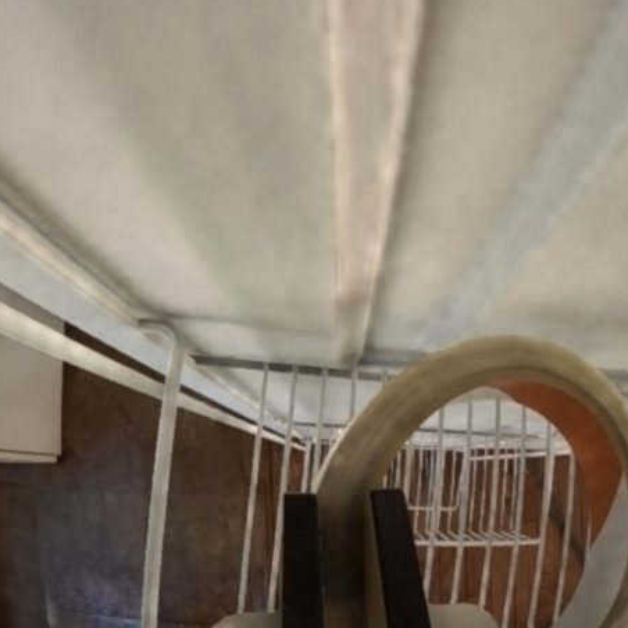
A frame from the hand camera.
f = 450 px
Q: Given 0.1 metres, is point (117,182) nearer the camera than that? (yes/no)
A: yes
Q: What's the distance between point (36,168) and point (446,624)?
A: 0.104 metres
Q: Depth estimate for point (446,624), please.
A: 0.058 metres
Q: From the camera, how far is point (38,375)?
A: 0.899 metres
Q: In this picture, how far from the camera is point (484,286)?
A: 0.119 metres
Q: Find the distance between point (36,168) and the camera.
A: 0.068 metres
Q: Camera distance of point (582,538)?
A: 0.815 metres
